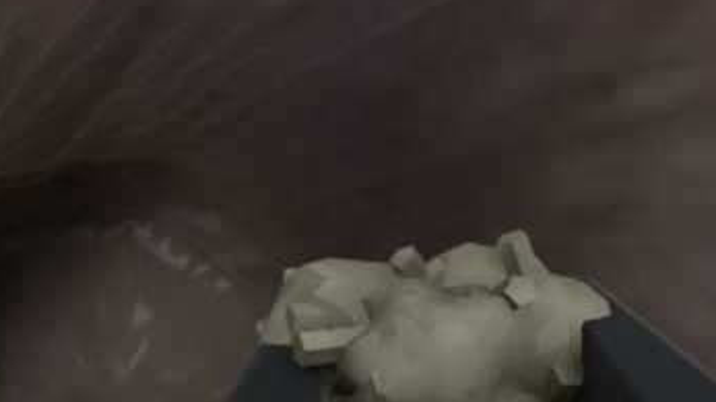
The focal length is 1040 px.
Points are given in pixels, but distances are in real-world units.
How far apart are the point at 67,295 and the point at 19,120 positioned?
0.14 m

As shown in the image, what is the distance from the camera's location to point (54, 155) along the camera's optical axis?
1.163 feet

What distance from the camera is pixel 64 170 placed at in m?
0.39

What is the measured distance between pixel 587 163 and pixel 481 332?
0.23 m

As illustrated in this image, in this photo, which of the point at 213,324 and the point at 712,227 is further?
the point at 213,324

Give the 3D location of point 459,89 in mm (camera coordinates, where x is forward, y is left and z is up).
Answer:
(282, -27, 30)

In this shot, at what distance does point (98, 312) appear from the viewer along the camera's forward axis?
0.42 meters

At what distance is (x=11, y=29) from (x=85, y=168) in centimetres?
22.0

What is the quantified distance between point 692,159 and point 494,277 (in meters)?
0.20

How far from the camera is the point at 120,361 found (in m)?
0.42

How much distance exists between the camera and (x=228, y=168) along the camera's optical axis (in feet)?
1.27

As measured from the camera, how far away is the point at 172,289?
0.43m

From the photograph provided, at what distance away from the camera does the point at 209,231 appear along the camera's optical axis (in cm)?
43.3

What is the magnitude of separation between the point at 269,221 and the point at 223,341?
0.06 m

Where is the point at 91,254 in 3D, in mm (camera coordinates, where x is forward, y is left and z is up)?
(418, 108, -22)

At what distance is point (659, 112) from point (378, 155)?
0.10 meters

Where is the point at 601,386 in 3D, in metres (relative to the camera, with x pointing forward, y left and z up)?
(0.062, -0.015, -0.011)

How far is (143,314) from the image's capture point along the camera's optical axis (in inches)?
16.77

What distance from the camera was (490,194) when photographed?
0.32 meters
